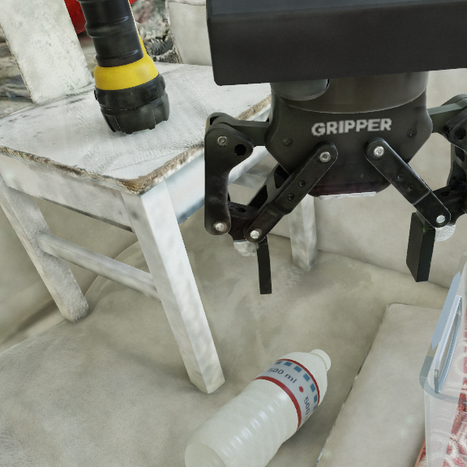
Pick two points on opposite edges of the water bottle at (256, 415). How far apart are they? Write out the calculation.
True size ≈ 5.9 cm
Opposite edges: (238, 394), (281, 444)
Apparent size = √((281 - 238)² + (444 - 394)²) = 66 px
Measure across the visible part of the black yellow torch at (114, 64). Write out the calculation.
True size ≈ 5.4 cm
Opposite edges: (94, 69), (151, 57)
Apparent size = √((151 - 94)² + (69 - 57)²) = 58 px
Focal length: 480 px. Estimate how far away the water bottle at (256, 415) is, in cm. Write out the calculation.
Distance from the camera = focal length × true size / apparent size = 480 × 5.9 / 66 = 42.9 cm
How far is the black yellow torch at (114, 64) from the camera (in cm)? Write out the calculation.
Distance from the camera = focal length × true size / apparent size = 480 × 5.4 / 58 = 44.7 cm
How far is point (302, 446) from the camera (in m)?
0.472
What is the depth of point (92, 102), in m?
0.559
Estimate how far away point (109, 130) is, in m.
0.481
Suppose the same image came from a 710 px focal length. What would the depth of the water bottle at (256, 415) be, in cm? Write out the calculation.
Distance from the camera = focal length × true size / apparent size = 710 × 5.9 / 66 = 63.5 cm
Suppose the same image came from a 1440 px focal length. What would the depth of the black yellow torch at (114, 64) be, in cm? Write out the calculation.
Distance from the camera = focal length × true size / apparent size = 1440 × 5.4 / 58 = 134.1 cm
